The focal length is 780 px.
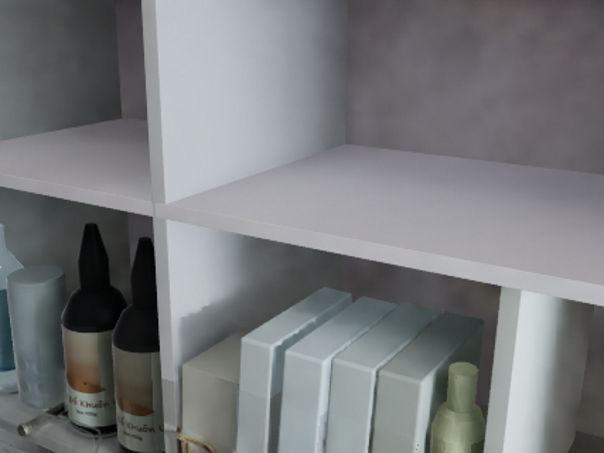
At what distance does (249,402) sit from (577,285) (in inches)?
5.93

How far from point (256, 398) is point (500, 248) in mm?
123

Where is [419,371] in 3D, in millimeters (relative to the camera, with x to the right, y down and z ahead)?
(45, 56, 298)

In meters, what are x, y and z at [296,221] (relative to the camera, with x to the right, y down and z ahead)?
(-0.002, -0.002, 0.311)

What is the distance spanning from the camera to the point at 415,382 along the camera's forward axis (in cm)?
29.1

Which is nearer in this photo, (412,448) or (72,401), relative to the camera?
(412,448)

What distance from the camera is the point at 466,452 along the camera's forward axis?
295 mm

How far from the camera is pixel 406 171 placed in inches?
15.62

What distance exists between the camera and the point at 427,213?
32.4 cm

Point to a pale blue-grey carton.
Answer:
[348,381]

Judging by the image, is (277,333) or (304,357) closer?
(304,357)

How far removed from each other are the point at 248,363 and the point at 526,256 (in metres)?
0.125

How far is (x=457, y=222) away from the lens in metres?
0.311

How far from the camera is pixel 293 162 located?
41.8 centimetres

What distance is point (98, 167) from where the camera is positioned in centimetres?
40.3

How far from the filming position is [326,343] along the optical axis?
32.2cm

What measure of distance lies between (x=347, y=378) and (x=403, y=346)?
0.099 feet

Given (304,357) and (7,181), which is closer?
(304,357)
